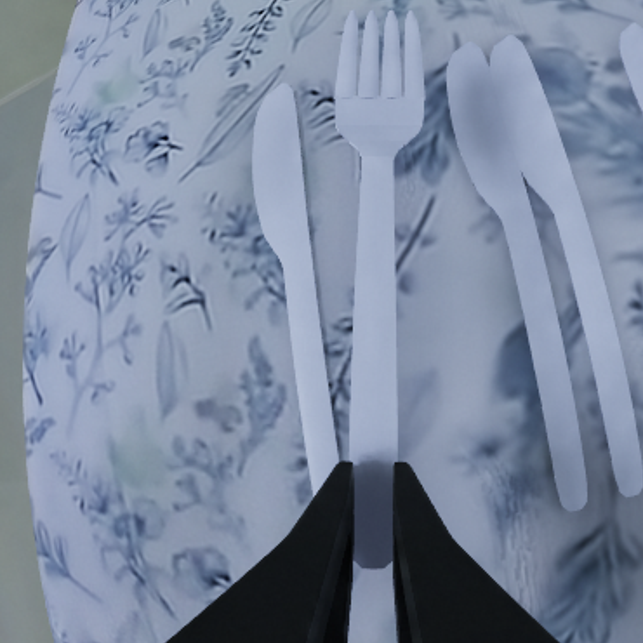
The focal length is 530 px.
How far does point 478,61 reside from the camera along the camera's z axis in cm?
17.7

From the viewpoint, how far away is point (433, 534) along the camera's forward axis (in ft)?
0.245

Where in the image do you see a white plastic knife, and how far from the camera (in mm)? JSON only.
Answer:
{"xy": [482, 132], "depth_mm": 170}

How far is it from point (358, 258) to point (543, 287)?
0.221 feet

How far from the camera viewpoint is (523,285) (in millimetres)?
155

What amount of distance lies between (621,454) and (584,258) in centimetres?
6.2

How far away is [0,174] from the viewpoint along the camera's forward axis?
1.386 m

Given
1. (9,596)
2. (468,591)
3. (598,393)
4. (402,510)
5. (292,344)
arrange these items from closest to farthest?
(468,591), (402,510), (598,393), (292,344), (9,596)

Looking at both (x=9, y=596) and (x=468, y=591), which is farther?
(x=9, y=596)

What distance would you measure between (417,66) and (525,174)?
0.052 metres

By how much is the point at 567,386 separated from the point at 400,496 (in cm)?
8.2

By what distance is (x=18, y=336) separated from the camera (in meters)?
1.211

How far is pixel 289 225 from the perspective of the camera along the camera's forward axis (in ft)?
0.597

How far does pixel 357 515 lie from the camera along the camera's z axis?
11.0 centimetres

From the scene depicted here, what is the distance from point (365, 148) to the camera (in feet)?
0.428

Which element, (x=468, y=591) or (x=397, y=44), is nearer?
(x=468, y=591)

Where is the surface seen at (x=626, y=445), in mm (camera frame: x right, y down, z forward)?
(89, 37, 135)

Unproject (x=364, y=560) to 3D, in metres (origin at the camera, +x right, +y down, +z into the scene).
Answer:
(0.008, 0.053, 0.108)
